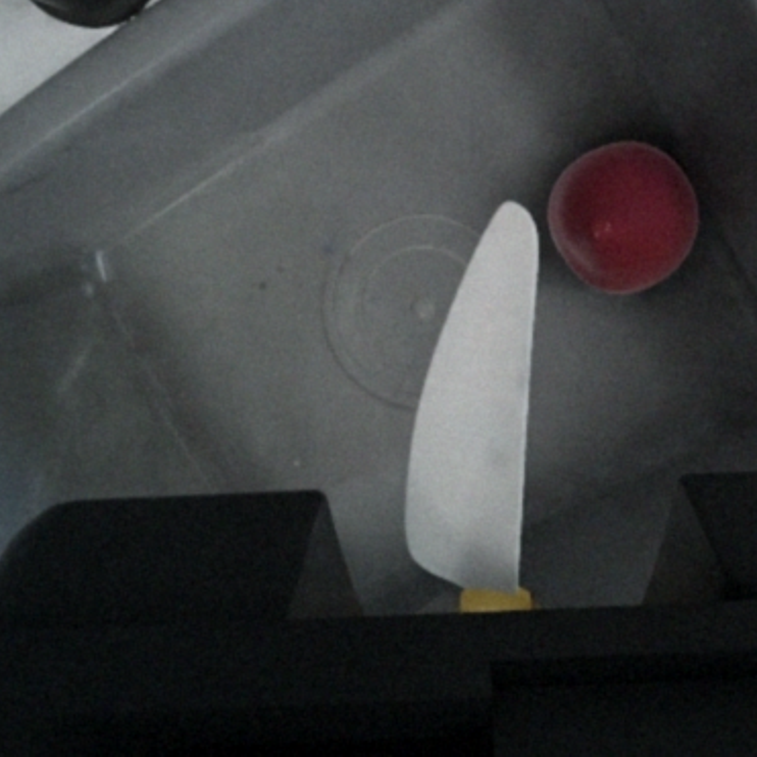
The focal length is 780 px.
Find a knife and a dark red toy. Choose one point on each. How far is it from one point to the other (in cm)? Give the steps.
Knife: at (472, 439), depth ~ 15.5 cm
Dark red toy: at (623, 235), depth ~ 19.1 cm
Gap in the image plane ~ 5.9 cm
Depth gap = 19.1 - 15.5 = 3.6 cm
Total distance = sqrt(gap in the image plane**2 + depth gap**2) = sqrt(5.9**2 + 3.6**2) = 6.9 cm
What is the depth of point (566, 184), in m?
0.20
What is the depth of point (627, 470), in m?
0.25
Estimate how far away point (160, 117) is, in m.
0.19
